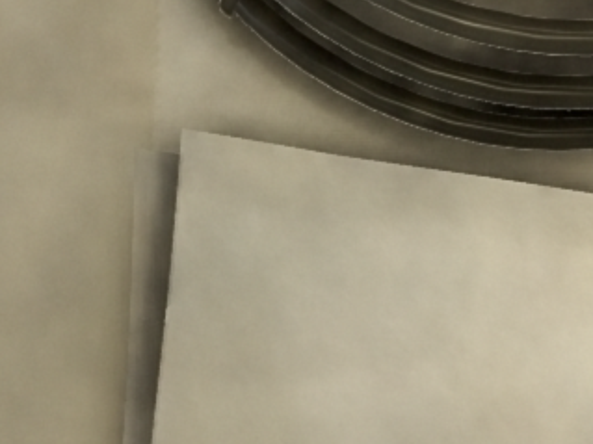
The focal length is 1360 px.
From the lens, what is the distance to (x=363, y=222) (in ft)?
0.85

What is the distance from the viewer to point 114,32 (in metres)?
0.28

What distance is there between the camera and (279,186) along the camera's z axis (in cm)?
25.9

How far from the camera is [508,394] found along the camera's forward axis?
25.1 cm

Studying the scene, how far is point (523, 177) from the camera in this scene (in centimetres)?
27.7

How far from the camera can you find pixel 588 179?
279 mm

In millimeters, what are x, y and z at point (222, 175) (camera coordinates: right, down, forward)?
(-14, -9, 257)

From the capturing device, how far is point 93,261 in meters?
0.26

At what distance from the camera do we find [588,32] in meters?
0.25

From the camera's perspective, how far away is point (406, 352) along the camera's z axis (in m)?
0.25
